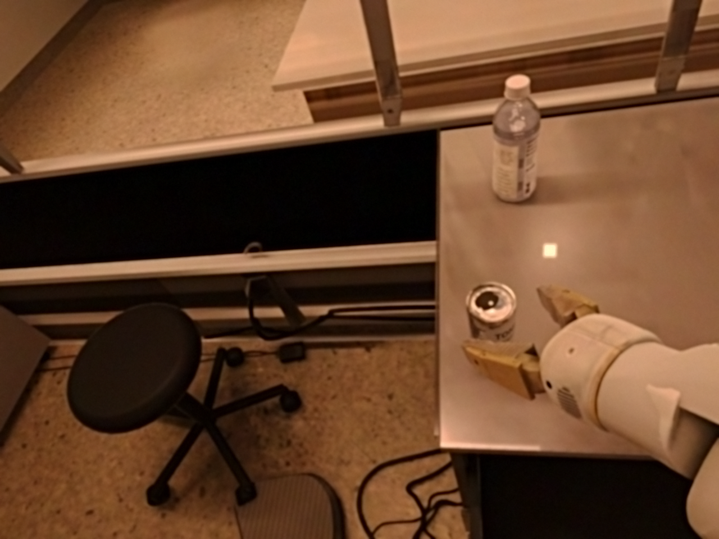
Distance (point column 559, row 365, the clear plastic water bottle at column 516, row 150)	38.9 centimeters
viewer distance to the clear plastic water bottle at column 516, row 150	68.0 centimeters
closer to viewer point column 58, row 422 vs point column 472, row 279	Point column 472, row 279
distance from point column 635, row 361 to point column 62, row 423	192.0 centimeters
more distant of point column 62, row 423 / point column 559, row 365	Point column 62, row 423
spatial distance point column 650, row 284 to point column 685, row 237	9.7 centimeters
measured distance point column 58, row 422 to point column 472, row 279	169.6 centimeters
